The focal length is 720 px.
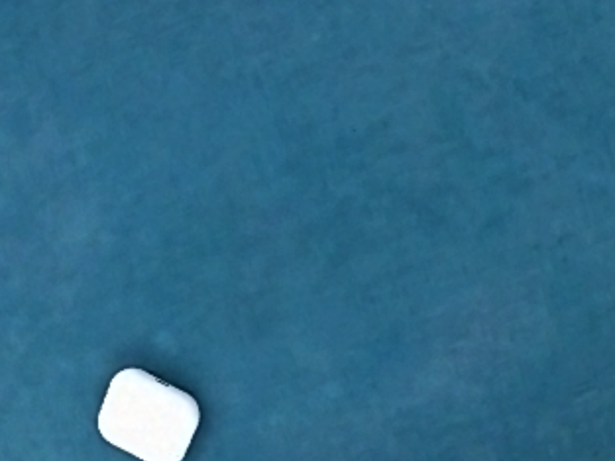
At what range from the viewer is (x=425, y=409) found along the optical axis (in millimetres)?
372

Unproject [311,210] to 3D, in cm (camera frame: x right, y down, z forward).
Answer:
(0.2, -1.0, 37.4)

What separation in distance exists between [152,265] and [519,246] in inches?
7.70

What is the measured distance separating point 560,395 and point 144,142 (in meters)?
0.26

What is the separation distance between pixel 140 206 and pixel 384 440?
0.18m

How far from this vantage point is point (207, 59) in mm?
376

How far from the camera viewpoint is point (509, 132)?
1.177 ft

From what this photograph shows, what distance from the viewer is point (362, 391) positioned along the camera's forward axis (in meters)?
0.38

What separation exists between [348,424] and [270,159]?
0.15 metres

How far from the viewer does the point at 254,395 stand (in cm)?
38.4

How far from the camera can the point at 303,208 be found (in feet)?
1.23

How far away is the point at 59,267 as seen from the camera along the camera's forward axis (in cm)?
39.4

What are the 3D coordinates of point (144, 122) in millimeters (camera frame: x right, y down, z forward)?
(-88, -60, 383)

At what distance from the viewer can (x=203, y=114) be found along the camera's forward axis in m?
0.38

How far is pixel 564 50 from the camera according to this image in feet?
1.16

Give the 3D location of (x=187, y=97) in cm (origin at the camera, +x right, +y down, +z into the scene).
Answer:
(-6.4, -7.2, 37.9)
